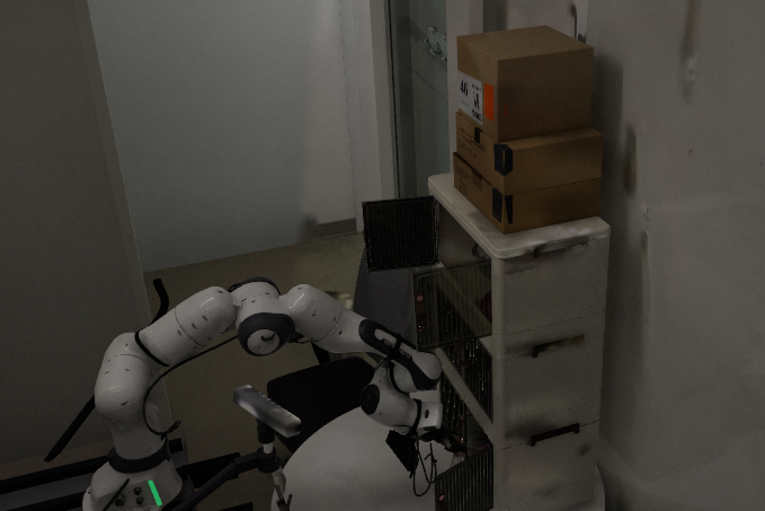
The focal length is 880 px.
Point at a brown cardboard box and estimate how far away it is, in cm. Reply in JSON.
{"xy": [543, 65], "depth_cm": 194.8}
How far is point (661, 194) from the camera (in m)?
1.98
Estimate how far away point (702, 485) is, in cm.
204.1
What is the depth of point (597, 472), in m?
2.51
